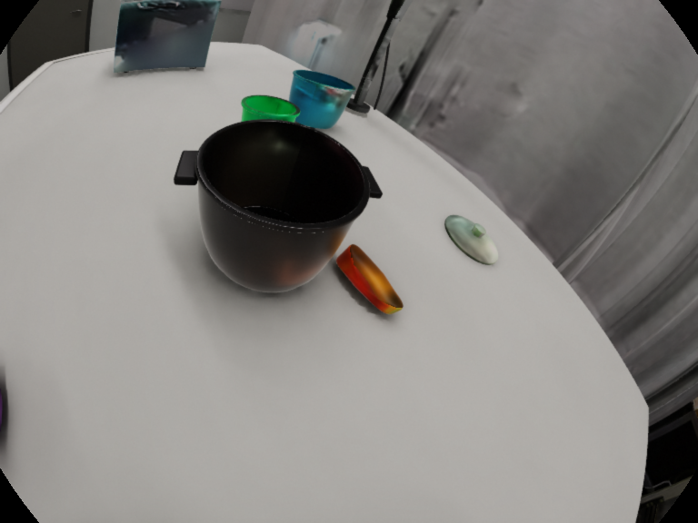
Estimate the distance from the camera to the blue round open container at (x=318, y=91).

~366 mm

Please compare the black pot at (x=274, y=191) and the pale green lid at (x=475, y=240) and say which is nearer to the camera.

The black pot

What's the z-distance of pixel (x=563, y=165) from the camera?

~462 mm

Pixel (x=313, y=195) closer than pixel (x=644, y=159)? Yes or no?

Yes

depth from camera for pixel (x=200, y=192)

~144 mm

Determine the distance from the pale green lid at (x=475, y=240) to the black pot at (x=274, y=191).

~253 mm

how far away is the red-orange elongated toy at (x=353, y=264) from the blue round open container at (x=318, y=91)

~304 mm

